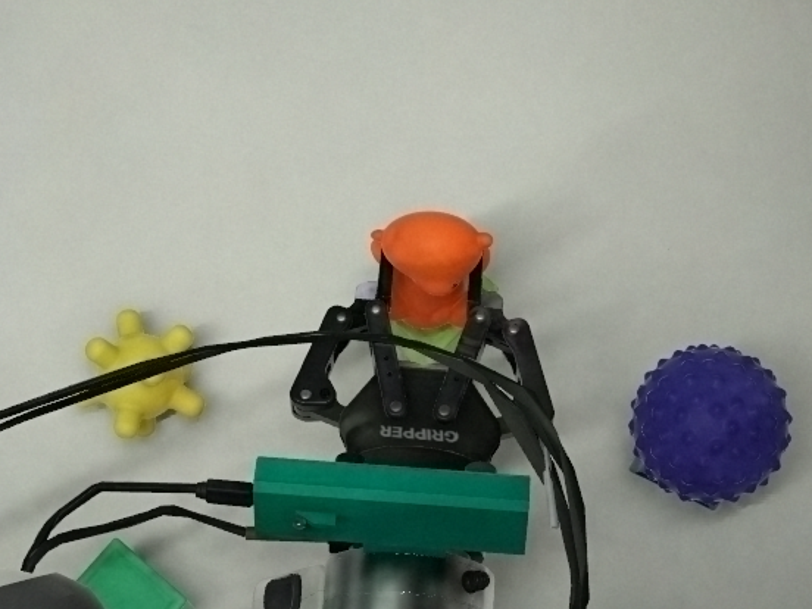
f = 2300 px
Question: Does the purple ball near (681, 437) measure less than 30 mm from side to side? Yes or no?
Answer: no

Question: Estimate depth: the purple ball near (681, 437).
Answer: 1198 mm

